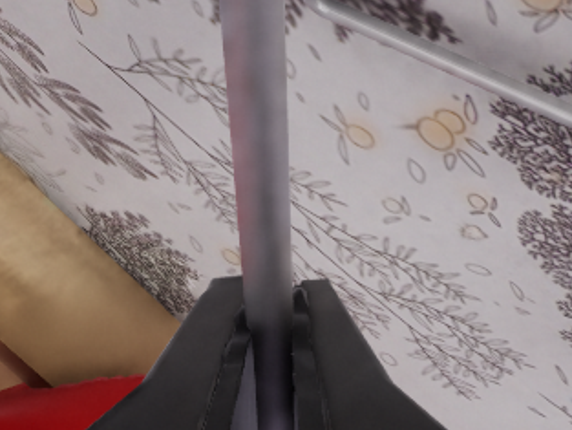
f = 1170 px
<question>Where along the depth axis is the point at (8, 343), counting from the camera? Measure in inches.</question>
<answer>16.2</answer>
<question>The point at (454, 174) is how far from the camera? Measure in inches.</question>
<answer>12.2</answer>
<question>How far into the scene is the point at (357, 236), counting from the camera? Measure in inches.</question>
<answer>14.0</answer>
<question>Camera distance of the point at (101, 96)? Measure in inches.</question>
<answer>14.4</answer>
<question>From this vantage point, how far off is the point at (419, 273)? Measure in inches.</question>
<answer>13.9</answer>
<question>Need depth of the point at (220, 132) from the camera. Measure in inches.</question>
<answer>13.7</answer>
